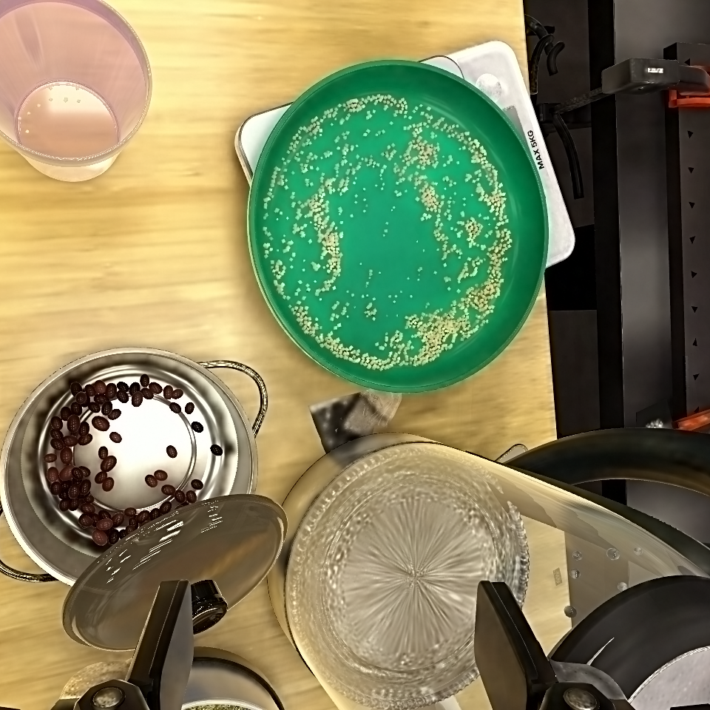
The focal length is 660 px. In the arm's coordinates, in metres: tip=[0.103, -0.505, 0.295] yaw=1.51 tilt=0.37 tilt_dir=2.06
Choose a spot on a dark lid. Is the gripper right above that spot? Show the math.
Dark lid: at (240, 527)
Where the gripper would land: (200, 453)
Offset right in the image ≈ 0.009 m
Offset up in the image ≈ -0.025 m
Image right, in the arm's axes = (cos(yaw), sin(yaw)) = (cos(1.51), sin(1.51)) = (0.061, 0.998)
Image up, in the arm's axes = (-sin(yaw), cos(yaw)) = (-0.998, 0.061)
Move = offset right · image right + offset up · image up = 0.009 · (0.061, 0.998) + (-0.025) · (-0.998, 0.061) = (0.025, 0.007) m
Goal = tip + move = (0.103, -0.505) + (0.025, 0.007) = (0.128, -0.498) m
Length of the move = √(0.025² + 0.007²) = 0.026 m
Lined up (within 0.02 m)? 0.026 ≥ 0.02, so no
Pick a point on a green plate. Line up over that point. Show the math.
Green plate: at (456, 101)
Where the gripper would land: (200, 453)
Offset right in the image ≈ 0.147 m
Offset up in the image ≈ 0.206 m
Image right, in the arm's axes = (cos(yaw), sin(yaw)) = (cos(1.51), sin(1.51)) = (0.061, 0.998)
Image up, in the arm's axes = (-sin(yaw), cos(yaw)) = (-0.998, 0.061)
Move = offset right · image right + offset up · image up = 0.147 · (0.061, 0.998) + 0.206 · (-0.998, 0.061) = (-0.197, 0.159) m
Goal = tip + move = (0.103, -0.505) + (-0.197, 0.159) = (-0.094, -0.346) m
Length of the move = √((-0.197)² + 0.159²) = 0.253 m
Lined up already (within 0.02 m)? 0.253 ≥ 0.02, so no
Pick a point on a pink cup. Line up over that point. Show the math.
Pink cup: at (94, 99)
Where the gripper would land: (200, 453)
Offset right in the image ≈ -0.057 m
Offset up in the image ≈ 0.196 m
Image right, in the arm's axes = (cos(yaw), sin(yaw)) = (cos(1.51), sin(1.51)) = (0.061, 0.998)
Image up, in the arm's axes = (-sin(yaw), cos(yaw)) = (-0.998, 0.061)
Move = offset right · image right + offset up · image up = -0.057 · (0.061, 0.998) + 0.196 · (-0.998, 0.061) = (-0.199, -0.045) m
Goal = tip + move = (0.103, -0.505) + (-0.199, -0.045) = (-0.096, -0.550) m
Length of the move = √((-0.199)² + (-0.045)²) = 0.204 m
Lined up already (within 0.02 m)? 0.204 ≥ 0.02, so no
